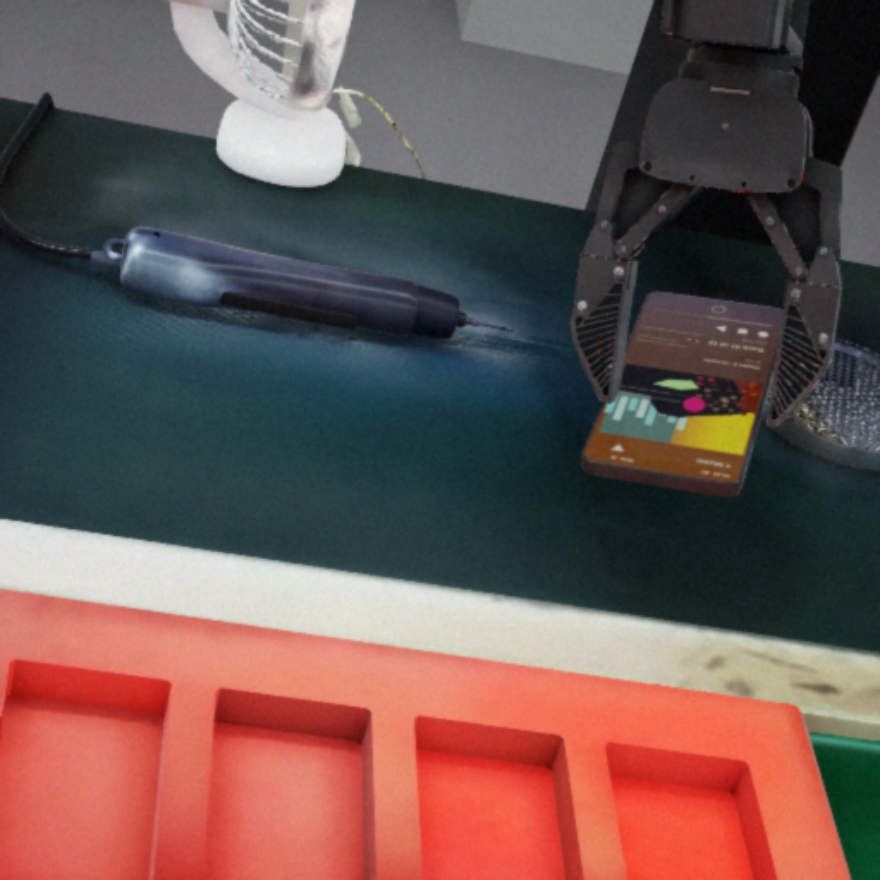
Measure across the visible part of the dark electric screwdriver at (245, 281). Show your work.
Real size ≈ 20.7 cm
Edge pixels: (91, 251), (465, 326)
Size in pixels = √((465 − 91)² + (326 − 251)²) = 381 px
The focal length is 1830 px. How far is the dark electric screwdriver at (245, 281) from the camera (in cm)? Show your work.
Distance from the camera = focal length × real size ÷ size in pixels = 1830 × 20.7 ÷ 381 = 99.4 cm
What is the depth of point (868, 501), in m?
1.002
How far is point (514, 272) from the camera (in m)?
1.109
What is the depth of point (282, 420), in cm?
93.2
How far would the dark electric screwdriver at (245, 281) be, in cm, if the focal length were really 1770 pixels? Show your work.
Distance from the camera = focal length × real size ÷ size in pixels = 1770 × 20.7 ÷ 381 = 96.2 cm
